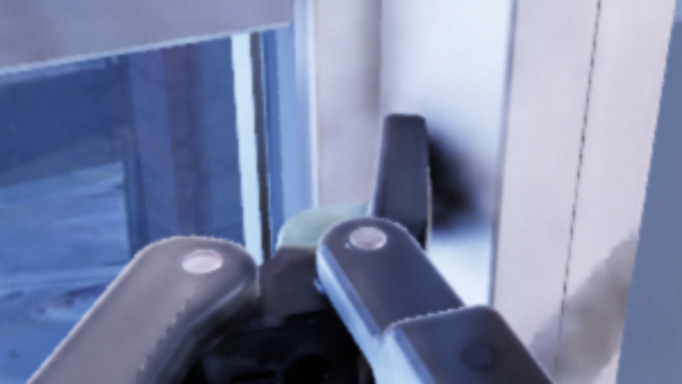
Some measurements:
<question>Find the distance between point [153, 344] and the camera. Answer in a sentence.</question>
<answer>It's about 10.1 cm away.</answer>
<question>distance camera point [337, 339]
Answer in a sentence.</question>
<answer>Point [337, 339] sits about 11.8 cm away.</answer>
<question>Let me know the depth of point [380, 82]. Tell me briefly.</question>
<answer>16.7 cm, roughly.</answer>
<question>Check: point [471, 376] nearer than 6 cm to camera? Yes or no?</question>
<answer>No</answer>
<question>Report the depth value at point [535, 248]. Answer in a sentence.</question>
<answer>The camera is 15.2 cm from point [535, 248].</answer>
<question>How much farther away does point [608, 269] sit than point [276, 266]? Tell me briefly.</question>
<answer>Looks like 4.0 cm.</answer>
